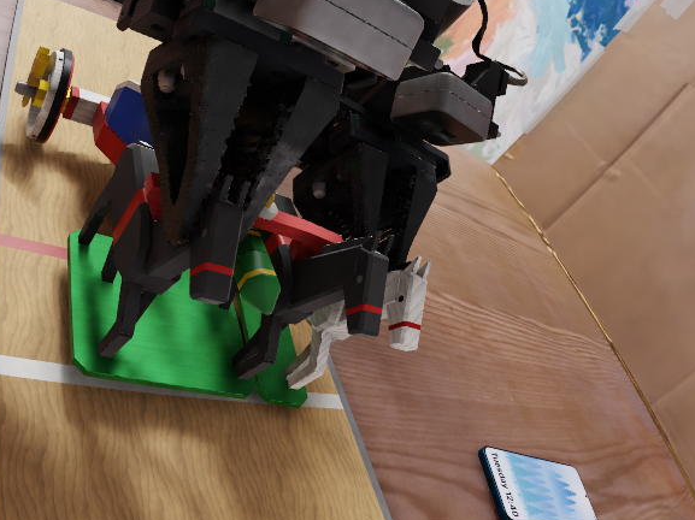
How far is the phone at pixel [567, 506] from me, looking through this camera (mm)?
=> around 517 mm
The spot at pixel [541, 86] nearer to the lens than the spot at pixel [98, 7]?
=> no
Please tell me the depth of the spot at pixel [381, 290] as seen from the camera. Report lengths in mm.
=> around 276 mm
the spot at pixel [321, 379] further from lens than the spot at pixel [16, 344]
=> yes
